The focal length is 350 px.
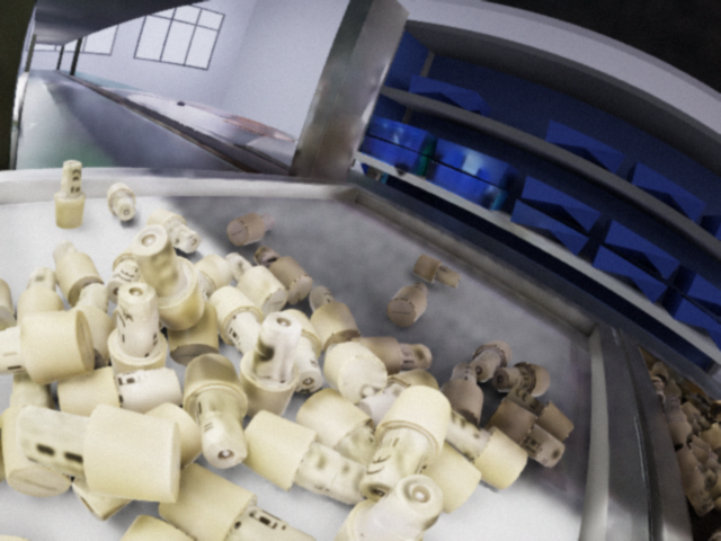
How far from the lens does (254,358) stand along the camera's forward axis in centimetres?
10.8

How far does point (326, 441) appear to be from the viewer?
0.10 meters

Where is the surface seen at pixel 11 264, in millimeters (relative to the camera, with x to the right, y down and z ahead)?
(-181, -3, 117)

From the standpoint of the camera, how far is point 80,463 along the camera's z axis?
4.8 cm

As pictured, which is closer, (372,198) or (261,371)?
(261,371)

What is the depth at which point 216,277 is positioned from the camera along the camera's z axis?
0.15 meters

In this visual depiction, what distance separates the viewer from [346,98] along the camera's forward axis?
1.533ft

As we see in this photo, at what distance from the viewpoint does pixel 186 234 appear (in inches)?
7.19

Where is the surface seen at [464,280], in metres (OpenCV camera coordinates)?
(0.105, 0.010, 0.342)

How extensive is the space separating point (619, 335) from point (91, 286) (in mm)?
468

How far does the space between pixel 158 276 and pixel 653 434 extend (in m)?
0.27

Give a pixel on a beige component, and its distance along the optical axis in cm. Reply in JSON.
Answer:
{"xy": [270, 437], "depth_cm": 9.0}

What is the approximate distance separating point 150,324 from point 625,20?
43.4 cm

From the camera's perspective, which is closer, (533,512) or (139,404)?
(139,404)

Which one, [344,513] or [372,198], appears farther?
[372,198]

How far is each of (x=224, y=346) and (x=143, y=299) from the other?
0.06 metres

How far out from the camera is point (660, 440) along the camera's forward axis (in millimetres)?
141

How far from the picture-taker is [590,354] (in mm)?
285
